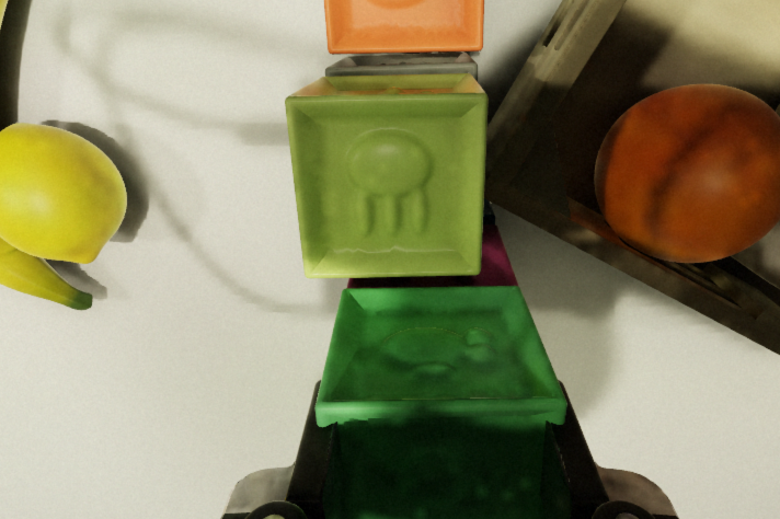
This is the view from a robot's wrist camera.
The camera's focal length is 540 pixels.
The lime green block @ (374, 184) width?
53 millimeters
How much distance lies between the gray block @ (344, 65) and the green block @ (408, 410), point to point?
148 millimeters
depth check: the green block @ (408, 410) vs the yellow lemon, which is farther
The yellow lemon
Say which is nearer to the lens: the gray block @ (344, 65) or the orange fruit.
The orange fruit
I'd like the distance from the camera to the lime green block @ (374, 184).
152 millimeters
